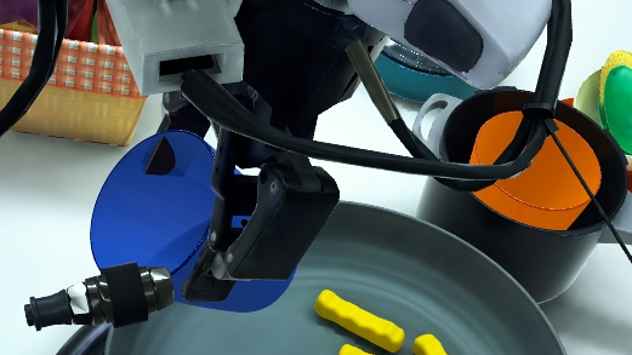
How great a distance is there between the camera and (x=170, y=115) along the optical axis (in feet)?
2.433

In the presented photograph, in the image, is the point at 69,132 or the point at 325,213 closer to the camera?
the point at 325,213

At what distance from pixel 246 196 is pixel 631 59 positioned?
1.473 ft

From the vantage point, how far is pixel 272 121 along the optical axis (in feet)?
2.139

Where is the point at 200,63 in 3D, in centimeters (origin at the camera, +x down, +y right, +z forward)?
(-4.0, -4.1, 56.2)

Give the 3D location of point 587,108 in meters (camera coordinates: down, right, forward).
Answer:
(-0.047, 0.184, 1.080)

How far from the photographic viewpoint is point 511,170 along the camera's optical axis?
1.872ft

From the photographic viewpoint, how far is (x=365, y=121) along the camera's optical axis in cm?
105.7

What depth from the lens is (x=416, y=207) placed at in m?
0.981

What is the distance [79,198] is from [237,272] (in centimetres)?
32.6

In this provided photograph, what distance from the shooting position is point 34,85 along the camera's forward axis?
0.473 m

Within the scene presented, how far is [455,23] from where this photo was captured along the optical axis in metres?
0.594

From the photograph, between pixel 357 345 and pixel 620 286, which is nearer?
pixel 357 345

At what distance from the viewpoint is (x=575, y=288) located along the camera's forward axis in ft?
3.228

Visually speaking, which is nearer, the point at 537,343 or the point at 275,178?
the point at 275,178

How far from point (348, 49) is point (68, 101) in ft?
1.259

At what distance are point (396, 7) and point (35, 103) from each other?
42.1 cm
